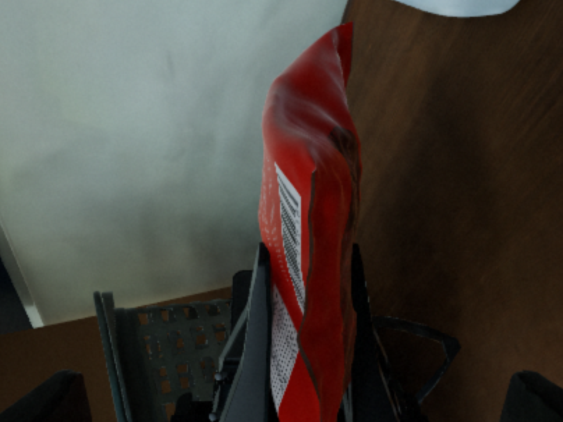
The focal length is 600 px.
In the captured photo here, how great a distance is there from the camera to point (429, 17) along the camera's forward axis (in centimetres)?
46.0

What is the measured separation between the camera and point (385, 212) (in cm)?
57.5

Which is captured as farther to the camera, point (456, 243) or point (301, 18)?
point (301, 18)

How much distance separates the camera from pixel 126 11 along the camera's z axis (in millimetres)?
506

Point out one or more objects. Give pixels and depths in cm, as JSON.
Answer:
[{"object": "red snack bag", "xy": [307, 295], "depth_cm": 11.9}]

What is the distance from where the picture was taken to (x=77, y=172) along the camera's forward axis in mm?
654

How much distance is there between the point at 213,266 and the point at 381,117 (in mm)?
482

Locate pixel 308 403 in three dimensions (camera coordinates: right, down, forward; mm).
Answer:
(7, 50, 153)

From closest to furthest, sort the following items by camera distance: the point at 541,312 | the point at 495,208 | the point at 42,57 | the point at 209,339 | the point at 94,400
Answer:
the point at 541,312 → the point at 495,208 → the point at 42,57 → the point at 209,339 → the point at 94,400

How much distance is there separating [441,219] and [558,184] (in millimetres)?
130

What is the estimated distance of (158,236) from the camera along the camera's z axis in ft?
2.692

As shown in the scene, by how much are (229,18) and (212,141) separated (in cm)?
17.0

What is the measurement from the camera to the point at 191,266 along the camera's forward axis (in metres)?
0.930

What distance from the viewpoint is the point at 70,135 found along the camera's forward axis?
60.4 cm

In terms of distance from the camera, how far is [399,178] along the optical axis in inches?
21.28

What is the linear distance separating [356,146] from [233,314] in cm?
11.8

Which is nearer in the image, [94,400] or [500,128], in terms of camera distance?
[500,128]

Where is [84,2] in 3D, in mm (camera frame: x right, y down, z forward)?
(-159, -167, 486)
